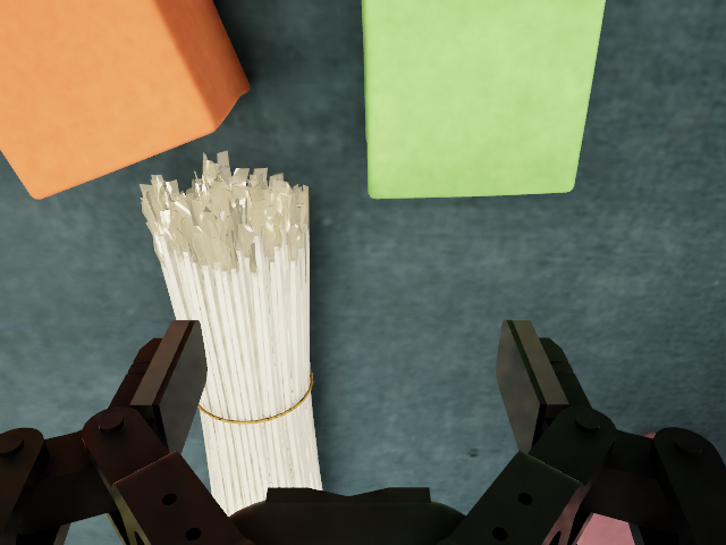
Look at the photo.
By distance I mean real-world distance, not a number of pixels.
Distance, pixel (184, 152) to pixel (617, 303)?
0.227 meters
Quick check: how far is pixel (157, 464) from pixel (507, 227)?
0.211 meters
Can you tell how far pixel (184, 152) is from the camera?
0.260 meters
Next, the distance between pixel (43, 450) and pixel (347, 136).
0.179 meters
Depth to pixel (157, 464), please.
0.107 meters
